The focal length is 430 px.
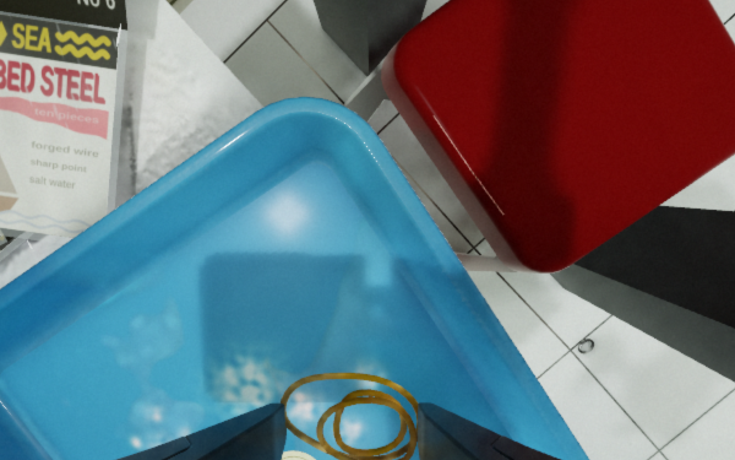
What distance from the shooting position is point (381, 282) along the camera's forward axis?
0.177 metres

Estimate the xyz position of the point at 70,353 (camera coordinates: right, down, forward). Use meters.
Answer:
(-0.126, 0.053, 0.182)

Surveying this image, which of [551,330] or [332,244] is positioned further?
[551,330]

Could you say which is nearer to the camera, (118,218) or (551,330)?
(118,218)

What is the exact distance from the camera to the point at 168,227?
0.163 metres

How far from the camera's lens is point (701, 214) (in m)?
0.540

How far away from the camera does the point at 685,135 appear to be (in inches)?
16.91

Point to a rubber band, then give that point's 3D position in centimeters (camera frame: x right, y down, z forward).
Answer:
(358, 454), at (-0.2, 6.0, 11.4)

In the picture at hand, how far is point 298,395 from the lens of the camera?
18.3cm

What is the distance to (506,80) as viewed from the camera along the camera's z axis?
1.396 ft

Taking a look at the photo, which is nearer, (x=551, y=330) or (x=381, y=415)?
(x=381, y=415)

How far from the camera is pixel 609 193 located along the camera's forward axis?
43.7cm

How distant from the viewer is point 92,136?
0.525 ft

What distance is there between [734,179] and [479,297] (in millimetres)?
1077

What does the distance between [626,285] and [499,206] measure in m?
0.241

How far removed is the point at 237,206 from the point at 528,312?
0.897 m

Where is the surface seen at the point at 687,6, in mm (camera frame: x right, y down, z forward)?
(315, -219, 416)

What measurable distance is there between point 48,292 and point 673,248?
62.3 centimetres
